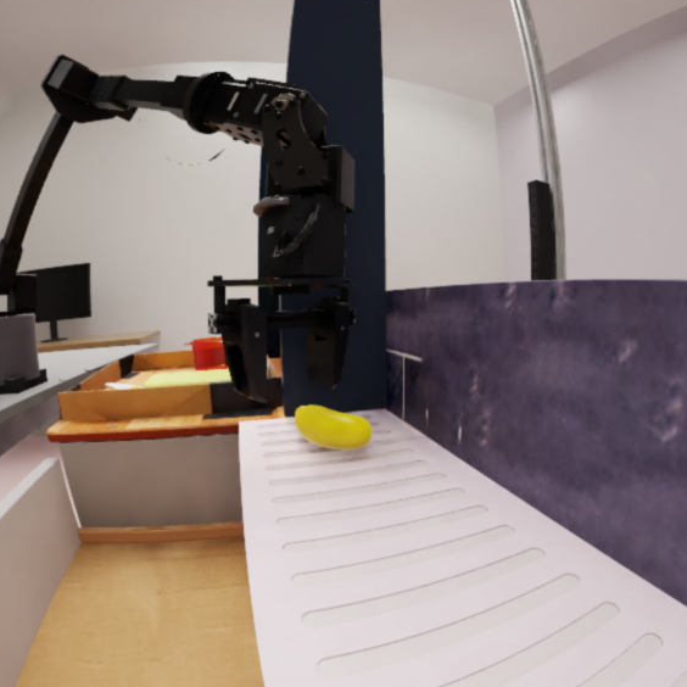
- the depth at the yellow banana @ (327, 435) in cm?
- 21 cm.
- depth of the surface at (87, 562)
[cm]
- 22 cm.
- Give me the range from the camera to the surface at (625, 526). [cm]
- 9 cm.
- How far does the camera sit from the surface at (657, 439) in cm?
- 9 cm.
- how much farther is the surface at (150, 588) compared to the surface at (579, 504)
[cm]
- 9 cm.
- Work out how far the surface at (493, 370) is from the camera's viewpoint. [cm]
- 17 cm.
